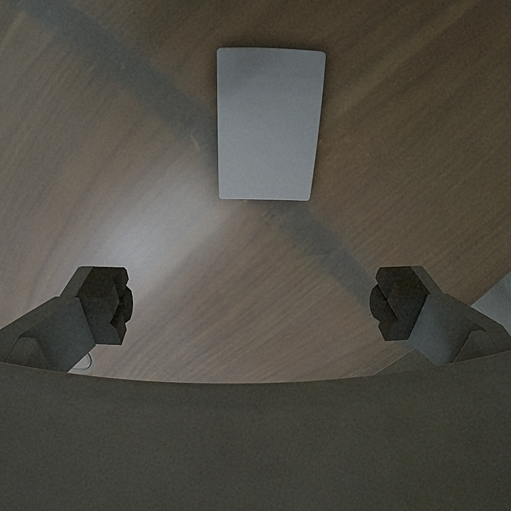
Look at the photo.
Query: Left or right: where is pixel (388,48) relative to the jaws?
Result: right
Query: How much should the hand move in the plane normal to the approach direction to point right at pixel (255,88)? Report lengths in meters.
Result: right 0.005 m / up 0.053 m
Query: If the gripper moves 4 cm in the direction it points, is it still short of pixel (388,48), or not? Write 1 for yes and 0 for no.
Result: 1
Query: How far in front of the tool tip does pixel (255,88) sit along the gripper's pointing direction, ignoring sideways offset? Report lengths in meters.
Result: about 0.087 m
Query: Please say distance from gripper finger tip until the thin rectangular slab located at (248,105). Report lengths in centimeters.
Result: about 9.8 cm
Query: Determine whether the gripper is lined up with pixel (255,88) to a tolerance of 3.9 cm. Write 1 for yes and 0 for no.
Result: 0
